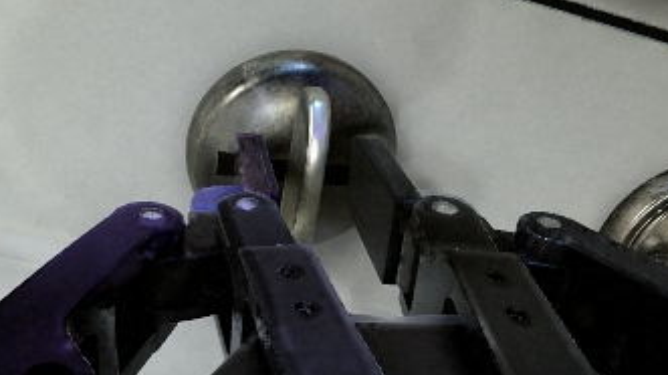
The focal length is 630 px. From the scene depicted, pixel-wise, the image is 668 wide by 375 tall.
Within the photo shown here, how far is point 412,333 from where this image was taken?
0.100m

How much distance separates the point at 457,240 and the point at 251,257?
4.2cm

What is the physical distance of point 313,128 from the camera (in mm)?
157

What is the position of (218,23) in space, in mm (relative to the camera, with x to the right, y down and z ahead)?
(-32, -46, 169)

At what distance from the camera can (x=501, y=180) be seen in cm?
21.1

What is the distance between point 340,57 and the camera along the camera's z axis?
0.181m

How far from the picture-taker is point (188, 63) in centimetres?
17.2

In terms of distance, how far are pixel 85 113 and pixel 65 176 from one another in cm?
2.1

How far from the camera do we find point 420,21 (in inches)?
7.16

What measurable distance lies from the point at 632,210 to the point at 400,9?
0.101 m

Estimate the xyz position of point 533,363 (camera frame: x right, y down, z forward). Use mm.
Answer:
(24, 22, 89)

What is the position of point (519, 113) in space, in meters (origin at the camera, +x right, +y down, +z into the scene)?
(0.054, -0.023, 0.202)

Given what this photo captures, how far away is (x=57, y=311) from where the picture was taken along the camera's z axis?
3.36 inches

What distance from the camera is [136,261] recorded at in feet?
0.340

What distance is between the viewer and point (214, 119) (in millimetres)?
171
